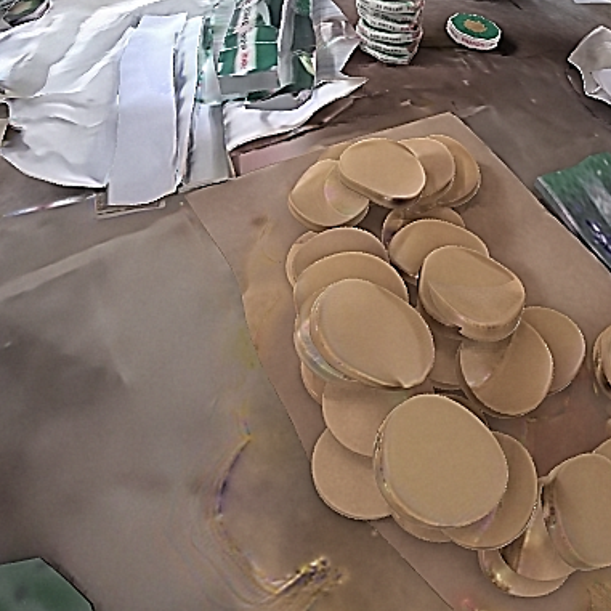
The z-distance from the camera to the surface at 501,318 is 37.2 cm.
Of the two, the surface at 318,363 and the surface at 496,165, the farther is the surface at 496,165.
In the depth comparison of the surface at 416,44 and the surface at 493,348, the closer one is the surface at 493,348.
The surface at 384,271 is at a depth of 39.8 cm.
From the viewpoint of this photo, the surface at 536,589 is 31.5 cm away.
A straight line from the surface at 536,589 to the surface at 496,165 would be 46.0 cm long.
